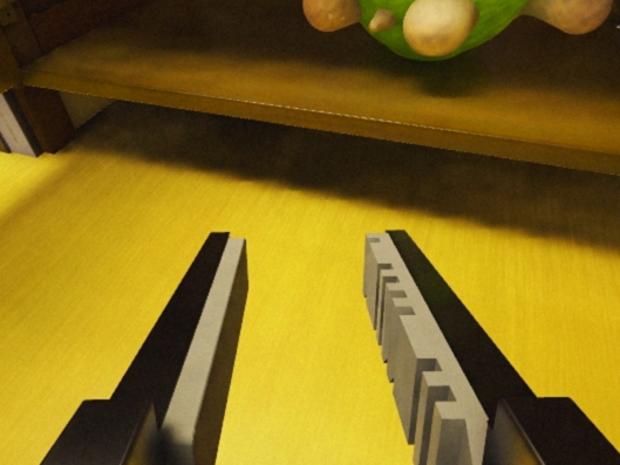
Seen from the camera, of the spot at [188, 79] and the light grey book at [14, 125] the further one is the light grey book at [14, 125].
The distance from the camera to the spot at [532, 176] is 39.5 centimeters.
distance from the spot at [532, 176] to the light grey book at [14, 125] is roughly 49.3 centimeters
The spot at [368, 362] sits 26.7 centimeters from the camera.
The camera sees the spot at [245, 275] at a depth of 7.6 centimeters.
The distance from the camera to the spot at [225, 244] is 7.3 centimeters.
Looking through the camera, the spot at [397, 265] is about 6.6 centimeters away.
